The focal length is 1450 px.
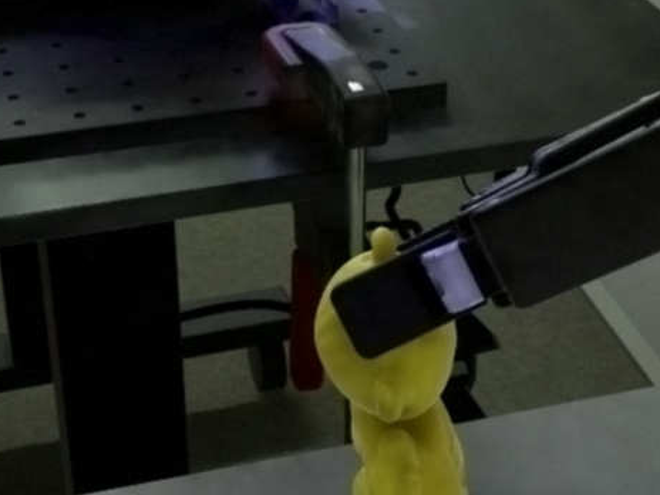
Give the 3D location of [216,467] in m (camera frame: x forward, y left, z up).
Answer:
(1.558, 0.120, -0.232)

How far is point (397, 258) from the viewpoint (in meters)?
0.38

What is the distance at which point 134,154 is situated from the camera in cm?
62.1

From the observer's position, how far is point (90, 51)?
680mm

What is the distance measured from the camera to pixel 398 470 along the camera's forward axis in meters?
0.39

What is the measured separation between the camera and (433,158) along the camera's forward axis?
622 mm

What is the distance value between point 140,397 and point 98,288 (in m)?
0.07

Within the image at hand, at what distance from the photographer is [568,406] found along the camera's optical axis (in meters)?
0.65

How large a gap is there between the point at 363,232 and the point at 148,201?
0.09 metres

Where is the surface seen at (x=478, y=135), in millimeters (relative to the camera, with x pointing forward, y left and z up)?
(637, -66, 49)

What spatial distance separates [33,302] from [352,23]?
0.86 m

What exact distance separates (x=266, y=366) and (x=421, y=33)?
928 mm

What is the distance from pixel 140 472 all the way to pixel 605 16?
0.34m

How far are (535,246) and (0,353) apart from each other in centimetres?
126.4

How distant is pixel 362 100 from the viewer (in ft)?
1.86

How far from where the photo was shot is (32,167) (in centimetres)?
61.2

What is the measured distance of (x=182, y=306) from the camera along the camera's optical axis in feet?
5.31

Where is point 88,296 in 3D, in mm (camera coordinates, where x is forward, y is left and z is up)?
(701, 116, -23)
